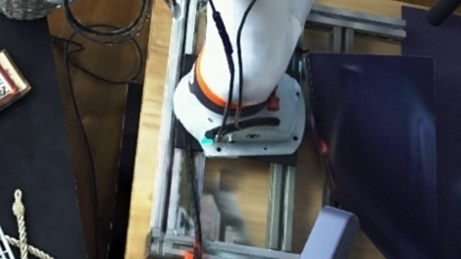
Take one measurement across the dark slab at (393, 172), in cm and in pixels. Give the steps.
Physical size: about 18.9 cm
Edges: (324, 175), (436, 171)
Size in the image = sqrt((436 - 324)^2 + (175 - 171)^2) = 112 px
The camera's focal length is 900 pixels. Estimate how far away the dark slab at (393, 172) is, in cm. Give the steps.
Depth = focal length * physical size / size in the image = 900 * 18.9 / 112 = 151.9 cm
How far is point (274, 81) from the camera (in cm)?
115.2
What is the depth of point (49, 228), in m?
1.70
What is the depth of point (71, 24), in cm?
131.0
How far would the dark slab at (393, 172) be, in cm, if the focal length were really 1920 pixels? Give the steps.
Depth = focal length * physical size / size in the image = 1920 * 18.9 / 112 = 324.0 cm
